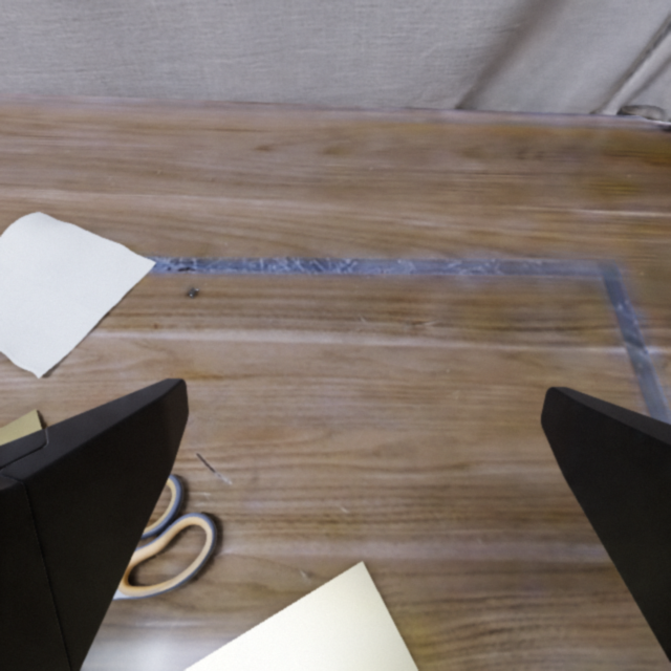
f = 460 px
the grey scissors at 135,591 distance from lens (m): 0.31
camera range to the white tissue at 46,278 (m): 0.44
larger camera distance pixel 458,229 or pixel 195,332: pixel 458,229
